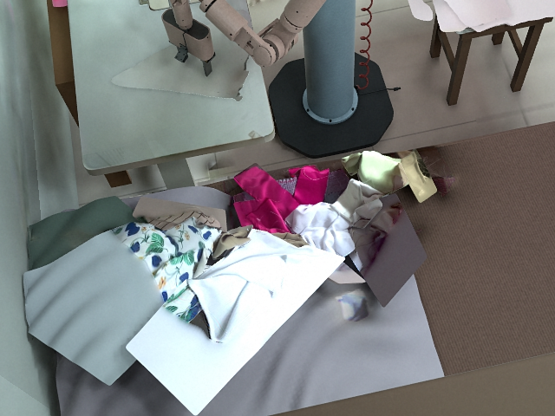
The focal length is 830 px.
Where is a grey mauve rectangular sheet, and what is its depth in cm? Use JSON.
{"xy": [378, 243], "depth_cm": 248.0}
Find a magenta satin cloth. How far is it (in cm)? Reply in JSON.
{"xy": [264, 217], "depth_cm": 255.4}
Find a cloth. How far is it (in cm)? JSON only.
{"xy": [90, 321], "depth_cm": 214.2}
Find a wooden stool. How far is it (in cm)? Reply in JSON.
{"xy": [457, 64], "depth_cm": 295.2}
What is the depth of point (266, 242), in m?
2.386
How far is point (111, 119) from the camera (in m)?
2.366
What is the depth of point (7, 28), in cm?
261.2
